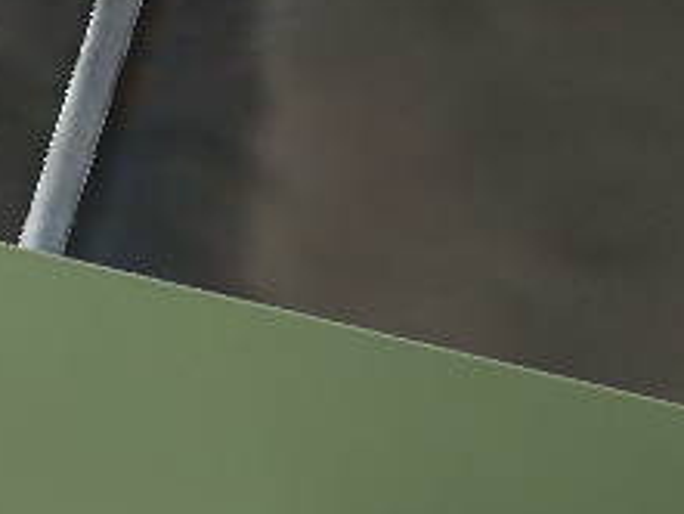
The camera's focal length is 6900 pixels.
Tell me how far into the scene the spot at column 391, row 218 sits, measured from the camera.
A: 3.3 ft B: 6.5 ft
B
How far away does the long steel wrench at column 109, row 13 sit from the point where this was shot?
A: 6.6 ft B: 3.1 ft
A
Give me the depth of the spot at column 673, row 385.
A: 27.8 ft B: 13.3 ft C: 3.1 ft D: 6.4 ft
D
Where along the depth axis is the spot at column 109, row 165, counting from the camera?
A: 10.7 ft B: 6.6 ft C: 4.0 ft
B
